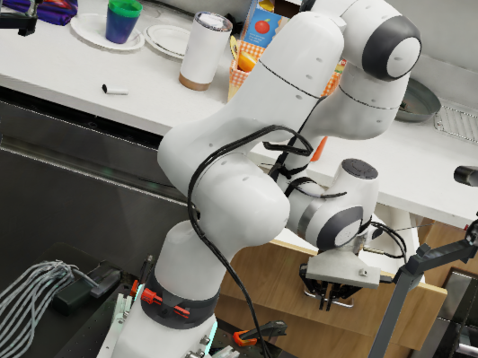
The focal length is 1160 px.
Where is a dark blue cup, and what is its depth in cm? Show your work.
Pixel: (118, 30)
Edges: (106, 21), (131, 30)
Apparent size = √((131 − 106)² + (30 − 21)²) = 27 px
Real size ≈ 6.3 cm
Distance = focal length × real size ÷ apparent size = 1160 × 6.3 ÷ 27 = 270.7 cm
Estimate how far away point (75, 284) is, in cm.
204.2
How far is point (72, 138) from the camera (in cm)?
247.2
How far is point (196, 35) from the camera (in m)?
2.58
